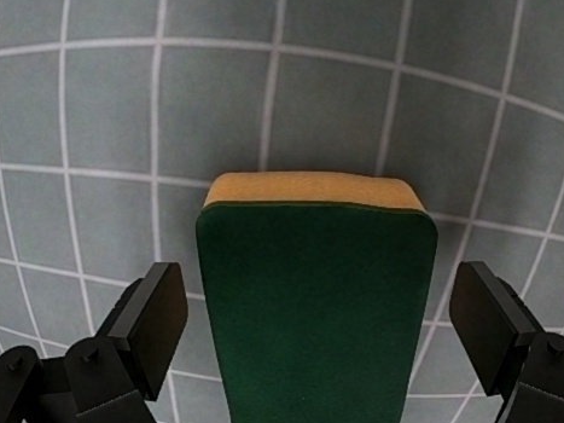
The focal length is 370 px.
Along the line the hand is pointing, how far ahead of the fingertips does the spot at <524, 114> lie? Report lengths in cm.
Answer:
Roughly 2.0 centimeters
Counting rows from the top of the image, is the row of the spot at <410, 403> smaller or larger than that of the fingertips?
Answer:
Larger
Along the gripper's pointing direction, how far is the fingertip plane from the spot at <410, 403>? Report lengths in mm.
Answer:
Roughly 19 millimeters
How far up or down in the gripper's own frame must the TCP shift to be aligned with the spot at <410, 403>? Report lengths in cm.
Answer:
9.0 centimeters down
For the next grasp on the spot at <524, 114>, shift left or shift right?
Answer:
Right
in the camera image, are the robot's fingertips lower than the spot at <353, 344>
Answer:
Nope
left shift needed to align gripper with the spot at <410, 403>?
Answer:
Nope
